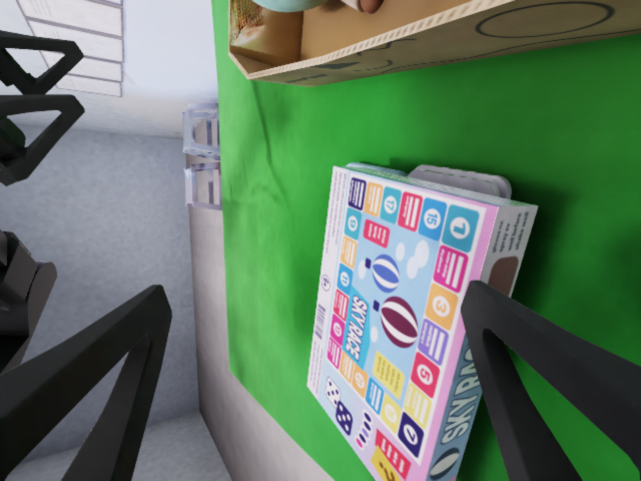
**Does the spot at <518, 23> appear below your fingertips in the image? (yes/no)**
No.

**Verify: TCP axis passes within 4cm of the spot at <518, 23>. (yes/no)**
No.

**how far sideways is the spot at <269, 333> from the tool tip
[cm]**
6.3 to the left

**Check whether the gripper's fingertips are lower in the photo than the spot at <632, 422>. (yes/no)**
No.

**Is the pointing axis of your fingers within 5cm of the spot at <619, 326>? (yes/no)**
No.

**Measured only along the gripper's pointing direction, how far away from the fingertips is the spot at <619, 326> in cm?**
1.0

